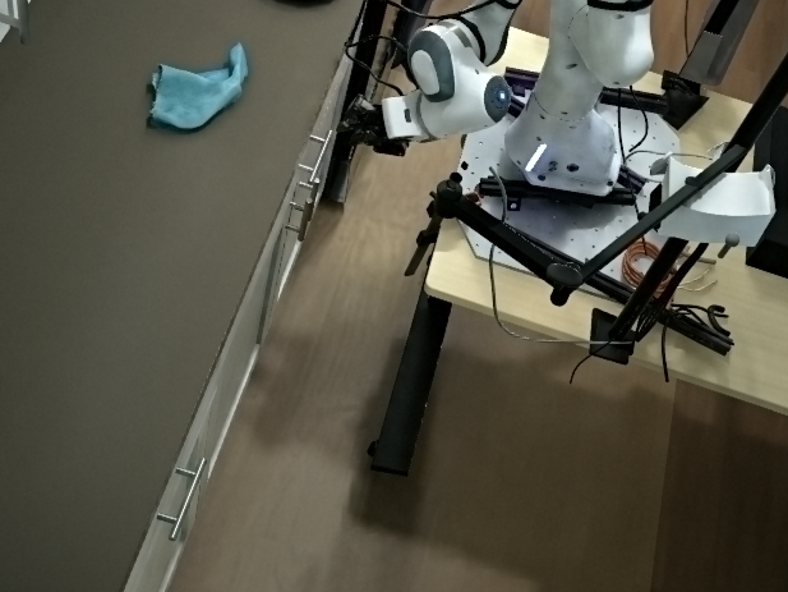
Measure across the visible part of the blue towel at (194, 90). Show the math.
Physical span: about 15.5 cm
Edges: (152, 102), (243, 78)
Span in the image = sqrt((243 - 152)^2 + (102 - 78)^2) = 94 px
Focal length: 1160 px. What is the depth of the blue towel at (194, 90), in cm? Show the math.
Distance = focal length * physical span / span in the image = 1160 * 15.5 / 94 = 191.3 cm
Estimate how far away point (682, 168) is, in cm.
157.3
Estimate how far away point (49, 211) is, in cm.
175.2
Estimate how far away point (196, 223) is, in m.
1.808
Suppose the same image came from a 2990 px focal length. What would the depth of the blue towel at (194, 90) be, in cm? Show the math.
Distance = focal length * physical span / span in the image = 2990 * 15.5 / 94 = 493.0 cm
